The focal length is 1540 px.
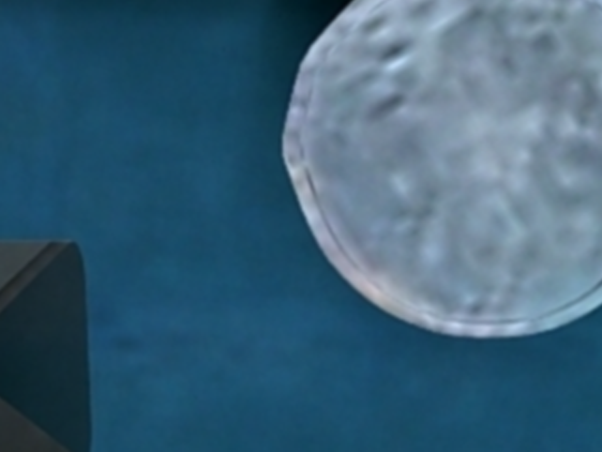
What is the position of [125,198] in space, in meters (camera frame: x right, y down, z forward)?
(-0.030, -0.005, 0.267)

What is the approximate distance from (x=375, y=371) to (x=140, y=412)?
42mm

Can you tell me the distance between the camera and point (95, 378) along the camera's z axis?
27.5cm

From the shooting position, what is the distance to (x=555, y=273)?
0.776ft

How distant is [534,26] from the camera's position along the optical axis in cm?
22.8

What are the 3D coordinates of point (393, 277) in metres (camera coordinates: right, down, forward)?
(0.014, 0.008, 0.239)

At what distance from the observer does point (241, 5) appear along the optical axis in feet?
0.85

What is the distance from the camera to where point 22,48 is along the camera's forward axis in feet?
0.86

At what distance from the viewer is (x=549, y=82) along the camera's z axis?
0.23 meters

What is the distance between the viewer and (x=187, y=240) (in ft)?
0.88

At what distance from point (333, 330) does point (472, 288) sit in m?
0.04

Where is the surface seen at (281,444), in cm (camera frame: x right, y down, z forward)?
(-0.3, 3.9, 27.5)

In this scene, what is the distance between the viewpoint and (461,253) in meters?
0.24

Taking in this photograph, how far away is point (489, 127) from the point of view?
0.762 ft
